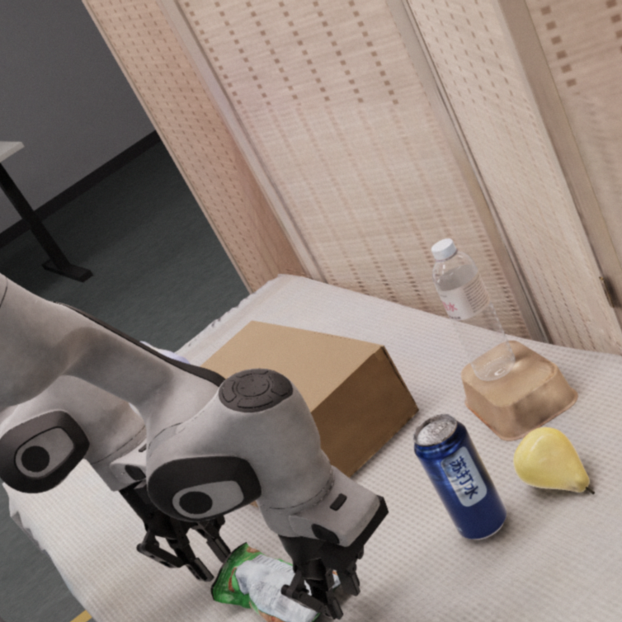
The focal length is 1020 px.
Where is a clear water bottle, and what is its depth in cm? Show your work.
Position in the image: (486, 360)
Edge pixels: (452, 324), (493, 306)
Apparent span = sqrt((493 - 452)^2 + (324 - 306)^2) = 45 px
Actual span ≈ 5.8 cm
Depth = focal length * actual span / apparent span = 1020 * 5.8 / 45 = 131.5 cm
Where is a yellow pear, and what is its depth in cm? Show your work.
Position in the image: (561, 465)
Edge pixels: (552, 489), (559, 430)
Apparent span = sqrt((559 - 552)^2 + (489 - 430)^2) = 59 px
Actual span ≈ 7.1 cm
Depth = focal length * actual span / apparent span = 1020 * 7.1 / 59 = 122.7 cm
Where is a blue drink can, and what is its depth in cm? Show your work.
Position in the image: (482, 518)
Edge pixels: (429, 418), (488, 536)
Apparent span = sqrt((488 - 429)^2 + (536 - 418)^2) = 132 px
Actual span ≈ 16.0 cm
Depth = focal length * actual span / apparent span = 1020 * 16.0 / 132 = 123.6 cm
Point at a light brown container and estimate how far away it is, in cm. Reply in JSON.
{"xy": [530, 377], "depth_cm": 136.2}
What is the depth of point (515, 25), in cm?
112.8
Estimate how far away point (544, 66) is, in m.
1.148
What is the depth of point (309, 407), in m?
1.403
